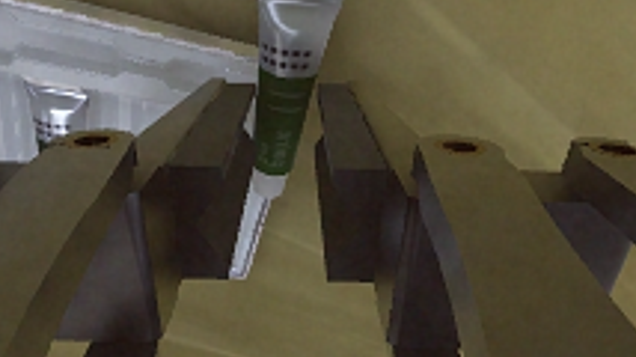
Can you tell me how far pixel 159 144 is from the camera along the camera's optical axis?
69mm

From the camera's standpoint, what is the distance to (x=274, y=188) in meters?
0.140

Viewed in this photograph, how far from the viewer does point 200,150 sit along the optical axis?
0.070 metres

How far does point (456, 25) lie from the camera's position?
0.166m

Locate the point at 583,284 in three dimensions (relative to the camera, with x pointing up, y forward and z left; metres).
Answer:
(-0.007, 0.030, -0.017)

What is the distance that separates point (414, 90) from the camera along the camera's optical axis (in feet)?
0.581

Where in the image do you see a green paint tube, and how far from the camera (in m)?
(283,66), 0.113 m

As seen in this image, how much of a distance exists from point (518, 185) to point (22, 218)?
43 millimetres

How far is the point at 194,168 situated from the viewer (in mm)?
63

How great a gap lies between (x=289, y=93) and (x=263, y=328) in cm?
16.3

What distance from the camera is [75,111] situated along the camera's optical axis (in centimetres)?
14.6

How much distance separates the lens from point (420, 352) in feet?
0.198

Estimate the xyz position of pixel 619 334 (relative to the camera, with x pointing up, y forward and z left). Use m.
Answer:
(-0.009, 0.025, -0.016)

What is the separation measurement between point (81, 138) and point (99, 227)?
0.020 meters
